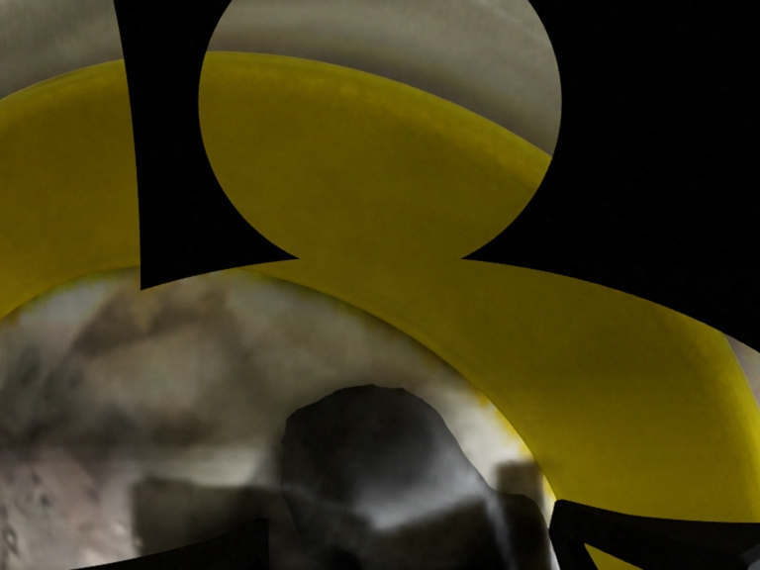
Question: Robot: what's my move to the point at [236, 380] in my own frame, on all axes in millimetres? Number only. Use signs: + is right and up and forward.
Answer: (-56, 47, 10)

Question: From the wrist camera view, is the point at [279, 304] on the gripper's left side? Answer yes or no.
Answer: yes

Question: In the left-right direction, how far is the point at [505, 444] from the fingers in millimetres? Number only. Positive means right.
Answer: 32

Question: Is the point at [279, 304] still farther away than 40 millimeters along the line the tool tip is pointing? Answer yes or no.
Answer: no

